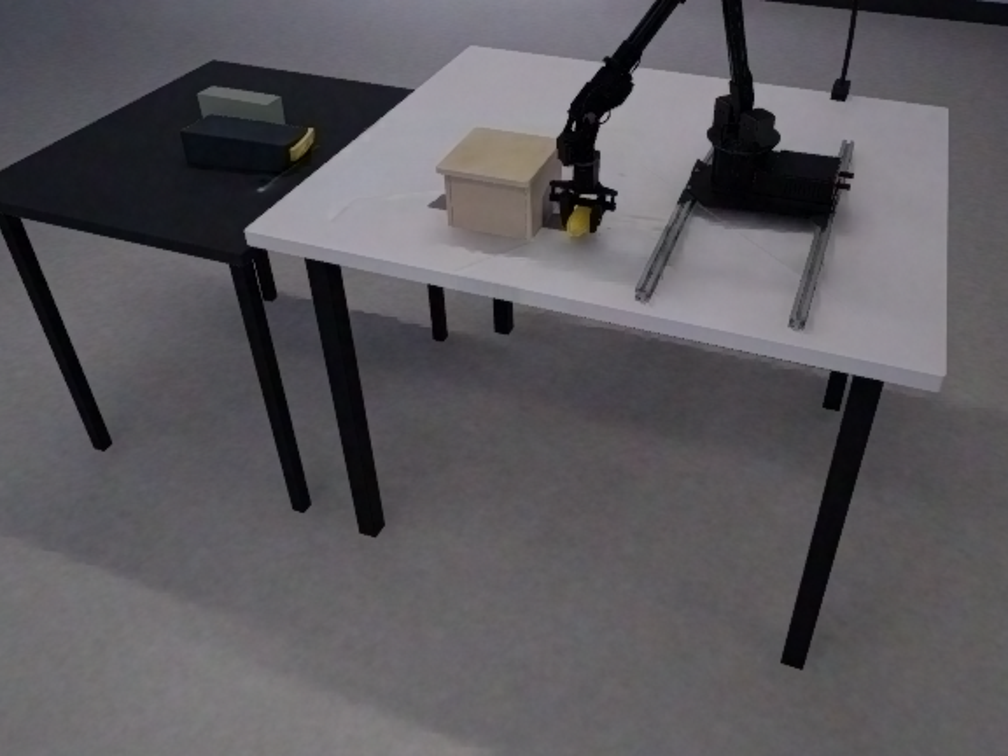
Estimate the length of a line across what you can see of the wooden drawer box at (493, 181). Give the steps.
Real span ~ 16.6 cm
Opposite edges: (435, 171), (545, 190)
Span in pixels = sqrt((545 - 435)**2 + (190 - 171)**2) = 112 px
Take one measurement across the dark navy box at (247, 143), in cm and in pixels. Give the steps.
Real span ~ 24.2 cm
Opposite edges: (180, 136), (311, 150)
Span in pixels = sqrt((311 - 180)**2 + (150 - 136)**2) = 132 px
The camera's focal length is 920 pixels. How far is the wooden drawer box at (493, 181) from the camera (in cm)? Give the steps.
Depth = focal length * real span / span in pixels = 920 * 16.6 / 112 = 136.4 cm
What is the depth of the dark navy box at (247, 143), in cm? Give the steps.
Depth = focal length * real span / span in pixels = 920 * 24.2 / 132 = 168.7 cm
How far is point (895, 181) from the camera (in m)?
1.537
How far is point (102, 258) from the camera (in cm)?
274.4
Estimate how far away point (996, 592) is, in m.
1.761
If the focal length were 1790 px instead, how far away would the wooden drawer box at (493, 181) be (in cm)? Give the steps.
Depth = focal length * real span / span in pixels = 1790 * 16.6 / 112 = 265.3 cm
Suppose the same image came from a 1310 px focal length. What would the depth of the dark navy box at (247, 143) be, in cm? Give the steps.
Depth = focal length * real span / span in pixels = 1310 * 24.2 / 132 = 240.2 cm
